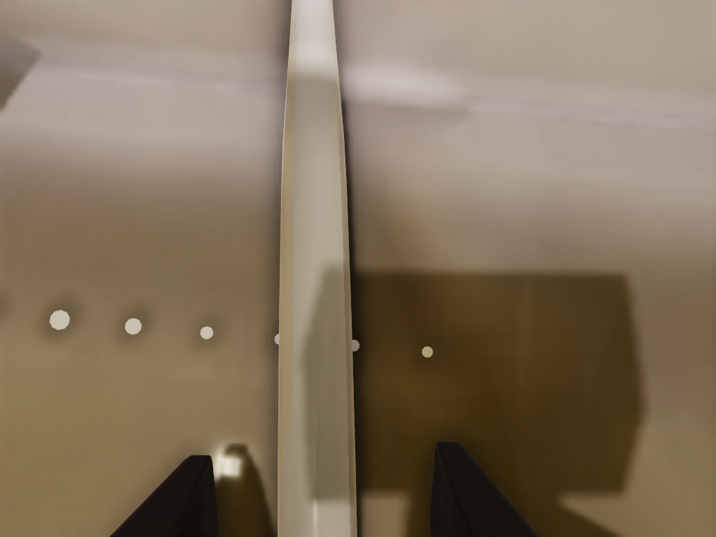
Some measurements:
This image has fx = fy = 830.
[INFO] the surface at (507, 521) camera distance: 3.3 inches.
[INFO] depth reading for the surface at (285, 106): 5.1 inches.
[INFO] estimated depth of the surface at (343, 156): 5.1 inches.
[INFO] measured depth of the surface at (319, 145): 5.0 inches.
[INFO] 3D distance between the surface at (319, 447) and the surface at (319, 145): 1.8 inches.
[INFO] depth of the surface at (336, 454): 4.7 inches.
[INFO] the surface at (319, 447) distance from viewpoint: 4.6 inches.
